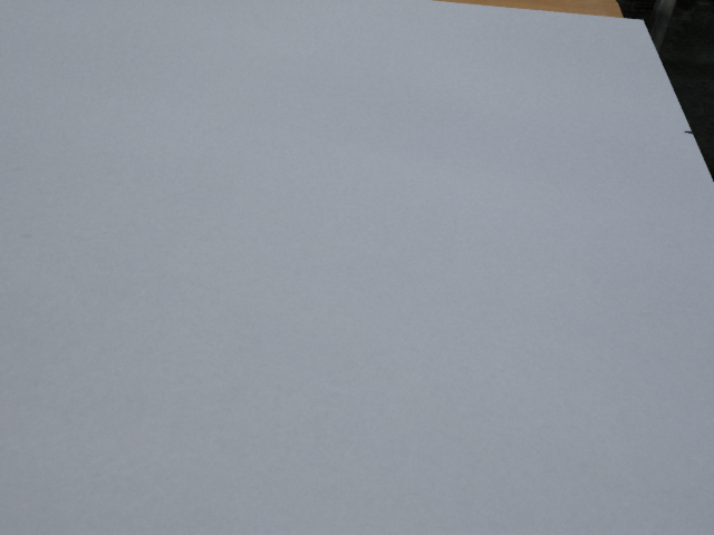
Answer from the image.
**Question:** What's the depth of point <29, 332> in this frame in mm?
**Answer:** 236

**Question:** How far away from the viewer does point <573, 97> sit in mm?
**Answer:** 371

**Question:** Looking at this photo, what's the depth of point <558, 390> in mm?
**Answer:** 228

